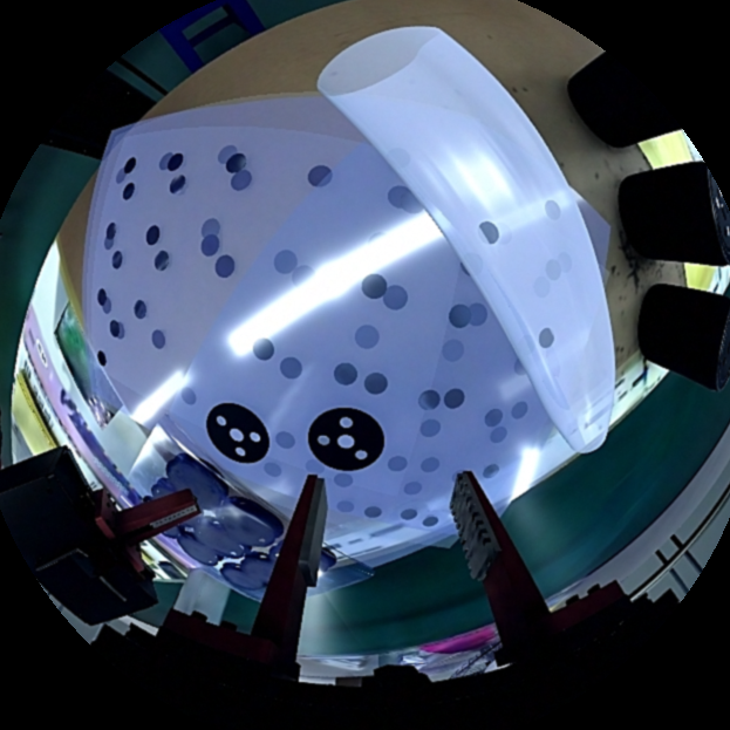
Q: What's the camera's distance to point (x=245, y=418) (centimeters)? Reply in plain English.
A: The photo places point (x=245, y=418) at a depth of 15.6 centimeters.
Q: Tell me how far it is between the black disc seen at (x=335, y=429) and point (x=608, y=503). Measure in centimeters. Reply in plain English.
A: Taking depth into account, the black disc seen at (x=335, y=429) and point (x=608, y=503) are 36.0 centimeters apart.
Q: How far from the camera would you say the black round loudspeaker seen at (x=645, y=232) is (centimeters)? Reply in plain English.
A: In this image, the depth of the black round loudspeaker seen at (x=645, y=232) is roughly 9.7 centimeters.
